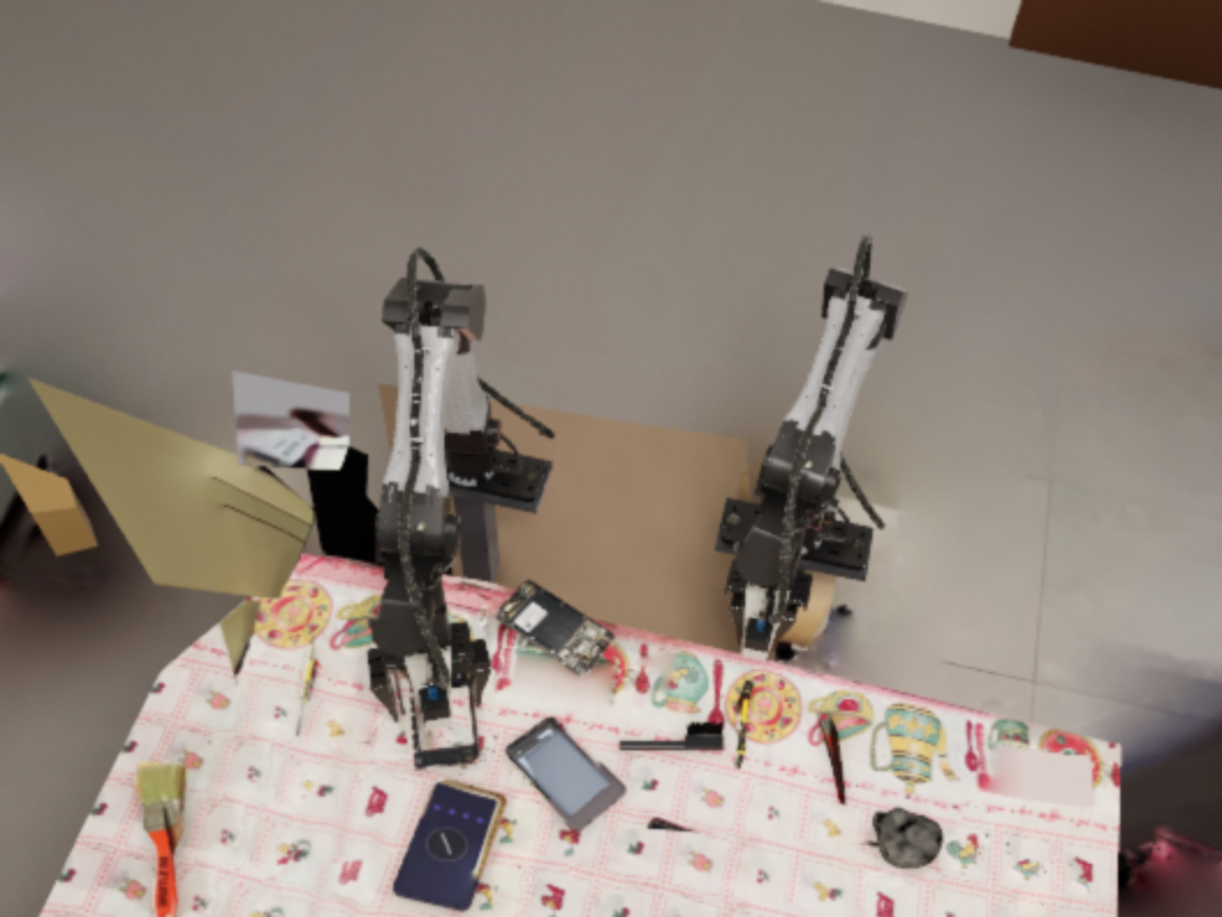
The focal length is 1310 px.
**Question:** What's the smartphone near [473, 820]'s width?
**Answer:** 0.09 metres

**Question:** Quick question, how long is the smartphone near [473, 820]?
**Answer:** 0.15 metres

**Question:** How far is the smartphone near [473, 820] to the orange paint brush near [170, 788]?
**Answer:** 0.35 metres

